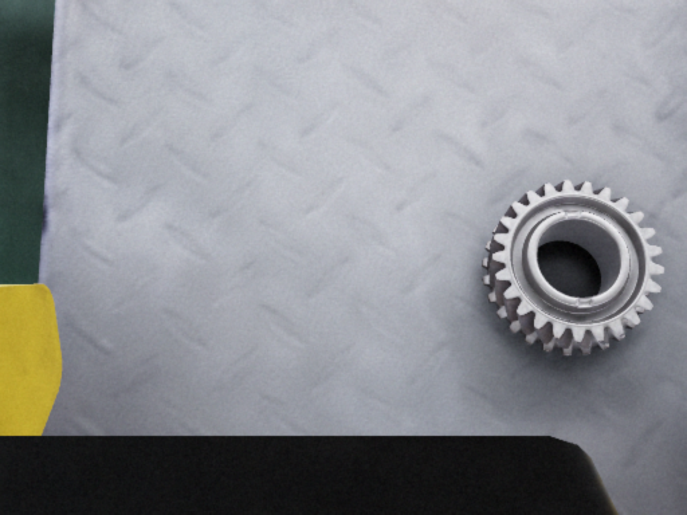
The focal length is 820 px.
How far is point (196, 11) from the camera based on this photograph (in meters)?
0.390

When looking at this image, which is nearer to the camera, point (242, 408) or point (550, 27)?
point (242, 408)

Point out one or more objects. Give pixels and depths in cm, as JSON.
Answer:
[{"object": "loose grey helical gear", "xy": [621, 247], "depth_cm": 31.9}]

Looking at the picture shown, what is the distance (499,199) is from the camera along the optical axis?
358 mm

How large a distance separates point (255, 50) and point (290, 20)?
0.074ft

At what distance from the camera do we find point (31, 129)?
1147 mm

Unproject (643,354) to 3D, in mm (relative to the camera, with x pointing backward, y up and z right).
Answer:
(-336, -40, 123)

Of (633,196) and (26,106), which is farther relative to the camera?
(26,106)

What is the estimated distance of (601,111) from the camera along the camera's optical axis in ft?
1.220

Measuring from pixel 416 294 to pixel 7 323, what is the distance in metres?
0.258

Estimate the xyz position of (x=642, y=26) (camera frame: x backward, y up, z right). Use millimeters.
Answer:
(-386, 109, 141)

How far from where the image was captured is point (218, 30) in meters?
0.386

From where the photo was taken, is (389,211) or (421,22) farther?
(421,22)

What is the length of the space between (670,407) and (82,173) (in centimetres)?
26.8

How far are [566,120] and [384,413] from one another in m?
0.157

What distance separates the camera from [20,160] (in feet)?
3.715

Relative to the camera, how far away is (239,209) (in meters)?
0.357

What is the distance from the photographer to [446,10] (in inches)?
15.34
